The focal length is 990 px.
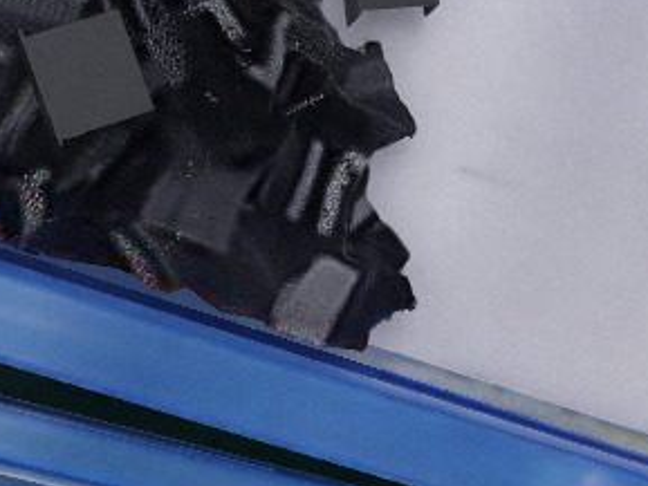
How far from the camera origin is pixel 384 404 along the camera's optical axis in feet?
0.680

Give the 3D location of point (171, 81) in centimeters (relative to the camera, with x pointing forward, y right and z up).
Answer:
(20.7, -3.2, 3.3)

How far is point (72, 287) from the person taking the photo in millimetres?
194

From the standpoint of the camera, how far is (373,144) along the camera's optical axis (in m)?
0.239

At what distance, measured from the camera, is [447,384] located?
0.252 metres

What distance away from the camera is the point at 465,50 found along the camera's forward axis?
10.17 inches

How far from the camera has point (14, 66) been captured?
0.194m

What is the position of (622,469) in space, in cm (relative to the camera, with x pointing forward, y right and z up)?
(22.5, 6.5, -5.0)

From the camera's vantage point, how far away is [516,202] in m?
0.255

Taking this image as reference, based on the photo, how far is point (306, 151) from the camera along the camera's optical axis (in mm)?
227

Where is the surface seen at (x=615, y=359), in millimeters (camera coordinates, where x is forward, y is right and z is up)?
(255, 71, -29)

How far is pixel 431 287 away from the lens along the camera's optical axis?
24.6 centimetres
